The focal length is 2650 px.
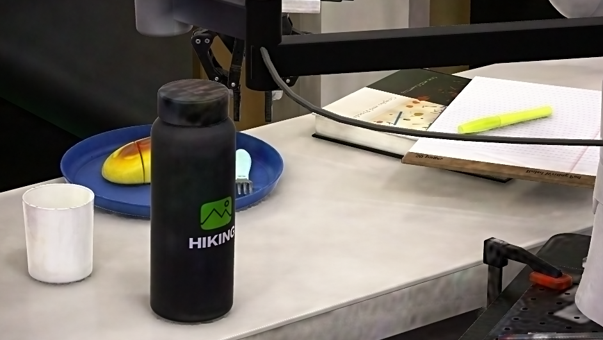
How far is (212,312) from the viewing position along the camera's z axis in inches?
101.13

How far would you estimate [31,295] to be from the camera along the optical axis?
2636 millimetres

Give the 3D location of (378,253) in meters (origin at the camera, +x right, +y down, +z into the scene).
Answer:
(0.080, 0.086, 2.741)

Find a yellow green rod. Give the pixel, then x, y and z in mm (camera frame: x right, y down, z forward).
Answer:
[479, 126], at (199, -48, 2969)

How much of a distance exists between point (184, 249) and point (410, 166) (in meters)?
0.51

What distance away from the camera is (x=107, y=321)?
2.58 meters

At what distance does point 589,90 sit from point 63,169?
0.64 meters

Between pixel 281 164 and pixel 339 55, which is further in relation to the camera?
pixel 281 164

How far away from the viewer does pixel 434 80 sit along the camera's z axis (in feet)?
10.39

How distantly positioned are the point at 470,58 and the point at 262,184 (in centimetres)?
111.1

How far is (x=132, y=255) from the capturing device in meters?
2.73

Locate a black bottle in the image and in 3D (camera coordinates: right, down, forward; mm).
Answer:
[189, 176], at (-106, 6, 2512)

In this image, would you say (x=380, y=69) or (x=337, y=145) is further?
(x=337, y=145)

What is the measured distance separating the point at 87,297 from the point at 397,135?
51.0cm

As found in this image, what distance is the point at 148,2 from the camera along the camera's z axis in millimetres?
1823

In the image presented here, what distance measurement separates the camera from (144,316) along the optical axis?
2.59 metres

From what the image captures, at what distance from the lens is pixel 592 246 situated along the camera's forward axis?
2.38 m

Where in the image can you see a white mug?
(64, 261)

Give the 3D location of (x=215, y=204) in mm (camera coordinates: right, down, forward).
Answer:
(-82, 33, 2529)

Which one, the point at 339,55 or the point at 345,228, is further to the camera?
the point at 345,228
